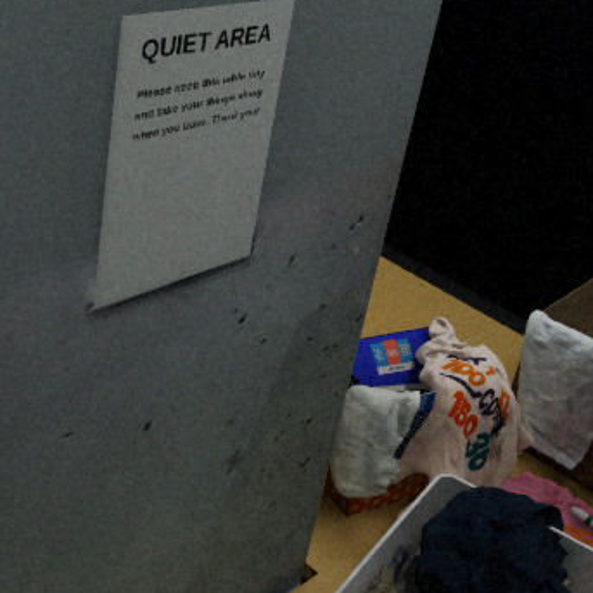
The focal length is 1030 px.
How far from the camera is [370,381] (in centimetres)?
172.5

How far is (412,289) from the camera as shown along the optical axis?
2.425m

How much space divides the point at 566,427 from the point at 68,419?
3.630 feet

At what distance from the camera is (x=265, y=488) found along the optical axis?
137.7cm

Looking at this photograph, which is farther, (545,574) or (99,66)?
(545,574)

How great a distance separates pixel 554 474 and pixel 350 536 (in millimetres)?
452

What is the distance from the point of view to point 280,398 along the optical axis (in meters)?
1.297

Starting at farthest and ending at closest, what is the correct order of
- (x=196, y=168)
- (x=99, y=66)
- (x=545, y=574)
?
1. (x=545, y=574)
2. (x=196, y=168)
3. (x=99, y=66)

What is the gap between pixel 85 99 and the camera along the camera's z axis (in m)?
0.828

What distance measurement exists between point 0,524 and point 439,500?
31.20 inches

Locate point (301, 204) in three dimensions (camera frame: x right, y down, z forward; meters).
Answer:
(0.005, -0.101, 1.133)

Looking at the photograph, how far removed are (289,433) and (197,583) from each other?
22.9 centimetres

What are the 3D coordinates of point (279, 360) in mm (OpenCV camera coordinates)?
(-22, 76, 1251)

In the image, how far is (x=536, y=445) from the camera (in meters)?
1.895

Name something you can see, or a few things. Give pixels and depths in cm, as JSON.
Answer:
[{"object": "navy cloth", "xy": [521, 567], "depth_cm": 144.3}]

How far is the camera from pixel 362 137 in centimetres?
116.1

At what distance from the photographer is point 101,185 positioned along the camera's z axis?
0.888m
